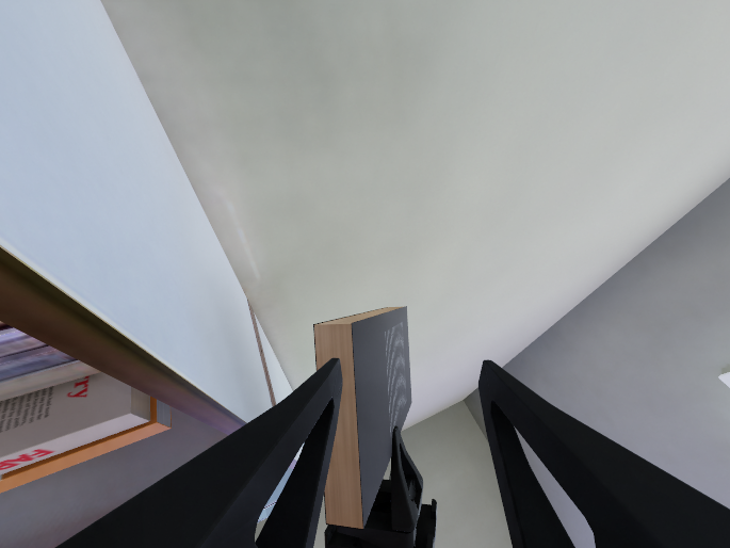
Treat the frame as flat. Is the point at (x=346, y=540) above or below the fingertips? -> below
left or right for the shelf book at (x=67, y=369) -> left
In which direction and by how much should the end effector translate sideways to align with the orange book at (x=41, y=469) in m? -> left 0.279
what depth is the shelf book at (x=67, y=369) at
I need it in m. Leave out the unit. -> 0.203
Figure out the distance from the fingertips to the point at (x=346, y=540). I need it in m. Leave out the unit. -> 0.249
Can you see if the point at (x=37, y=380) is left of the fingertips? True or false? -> true
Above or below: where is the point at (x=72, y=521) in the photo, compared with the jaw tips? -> below
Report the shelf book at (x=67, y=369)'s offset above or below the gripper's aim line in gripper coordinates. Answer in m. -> down 0.068
